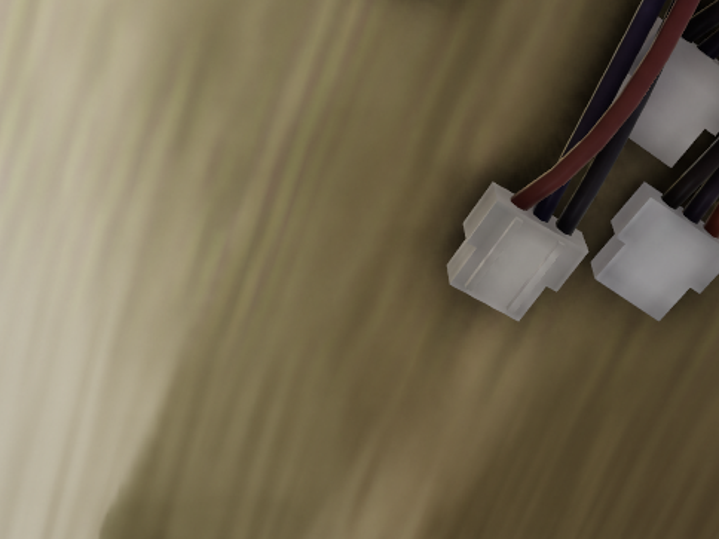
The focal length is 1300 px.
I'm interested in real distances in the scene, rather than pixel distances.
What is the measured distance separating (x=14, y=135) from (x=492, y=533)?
2.63 inches

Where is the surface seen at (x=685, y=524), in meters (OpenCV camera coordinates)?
(0.036, 0.028, 0.144)

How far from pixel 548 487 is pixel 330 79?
0.052 meters

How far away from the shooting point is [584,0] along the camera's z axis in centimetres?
11.6

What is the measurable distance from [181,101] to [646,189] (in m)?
0.044

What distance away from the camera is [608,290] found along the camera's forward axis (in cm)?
13.0

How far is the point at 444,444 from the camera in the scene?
0.137 m

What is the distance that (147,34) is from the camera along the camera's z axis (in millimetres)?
115

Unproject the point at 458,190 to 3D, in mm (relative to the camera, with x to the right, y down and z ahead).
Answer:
(9, -7, 124)

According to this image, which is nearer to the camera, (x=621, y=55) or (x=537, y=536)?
(x=621, y=55)

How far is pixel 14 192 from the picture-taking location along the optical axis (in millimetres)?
122

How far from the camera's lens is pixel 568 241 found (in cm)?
11.9

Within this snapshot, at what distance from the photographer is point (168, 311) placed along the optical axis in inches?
5.05

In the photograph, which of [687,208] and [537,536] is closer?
[687,208]

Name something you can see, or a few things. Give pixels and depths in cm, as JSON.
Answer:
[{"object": "wire assembly", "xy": [642, 248], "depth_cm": 12.2}]

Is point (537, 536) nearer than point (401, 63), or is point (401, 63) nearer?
point (401, 63)

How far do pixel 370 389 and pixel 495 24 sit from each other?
4.0 centimetres

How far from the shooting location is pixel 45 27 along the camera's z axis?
11.5cm
